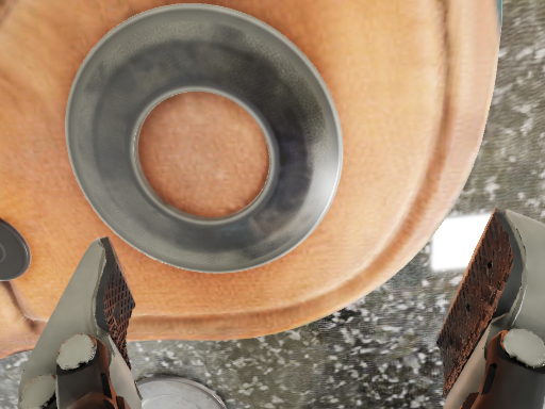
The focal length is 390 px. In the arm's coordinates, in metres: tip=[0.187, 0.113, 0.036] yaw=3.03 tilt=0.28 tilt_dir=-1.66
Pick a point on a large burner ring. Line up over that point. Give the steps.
Large burner ring: at (306, 190)
Spot straight below the gripper: (291, 163)
Error right in the image ~ 0.007 m
Error up in the image ~ -0.014 m
Image right, in the arm's axes = (cos(yaw), sin(yaw)) = (cos(3.03), sin(3.03)) = (-0.994, 0.111)
Image up, in the arm's axes = (-sin(yaw), cos(yaw)) = (-0.111, -0.994)
Move = error right * image right + error up * image up = 0.007 * (-0.994, 0.111) + (-0.014) * (-0.111, -0.994) = (-0.005, 0.015) m
Target = tip + move = (0.187, 0.113) + (-0.005, 0.015) = (0.182, 0.128) m
Distance to move = sqrt((-0.005)**2 + 0.015**2) = 0.016 m
Lined up already (within 0.02 m)? 0.016 < 0.02, so yes
